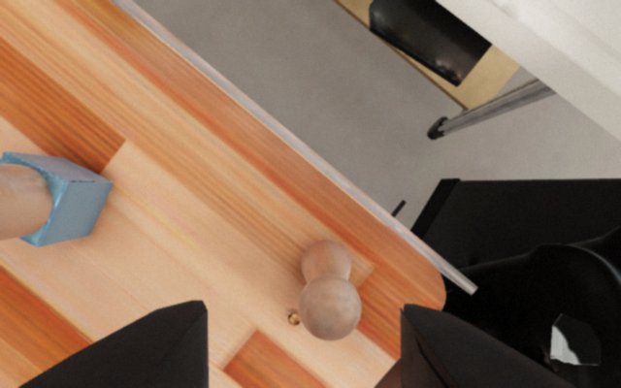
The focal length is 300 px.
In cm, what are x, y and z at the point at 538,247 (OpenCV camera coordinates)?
(19.4, 4.6, 25.6)

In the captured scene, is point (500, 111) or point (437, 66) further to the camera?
point (500, 111)

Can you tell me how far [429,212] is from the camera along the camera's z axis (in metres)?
0.634

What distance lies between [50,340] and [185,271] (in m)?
0.079

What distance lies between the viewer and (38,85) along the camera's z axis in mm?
149

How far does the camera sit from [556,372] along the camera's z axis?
7.72 inches

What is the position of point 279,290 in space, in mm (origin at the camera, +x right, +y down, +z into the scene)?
(-15, 48, 149)

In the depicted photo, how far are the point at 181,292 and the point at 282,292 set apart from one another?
0.166ft

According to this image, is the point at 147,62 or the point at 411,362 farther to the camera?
the point at 147,62

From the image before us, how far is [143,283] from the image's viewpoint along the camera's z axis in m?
0.151

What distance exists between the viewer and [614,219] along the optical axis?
0.842 ft

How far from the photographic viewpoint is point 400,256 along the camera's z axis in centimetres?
14.7

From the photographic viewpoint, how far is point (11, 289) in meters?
0.153

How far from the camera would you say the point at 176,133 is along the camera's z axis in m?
0.148

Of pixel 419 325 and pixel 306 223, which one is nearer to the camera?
pixel 419 325

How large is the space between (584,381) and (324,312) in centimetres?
19.2

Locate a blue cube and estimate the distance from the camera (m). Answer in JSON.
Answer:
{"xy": [87, 201], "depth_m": 0.137}

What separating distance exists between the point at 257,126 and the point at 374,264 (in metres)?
0.088
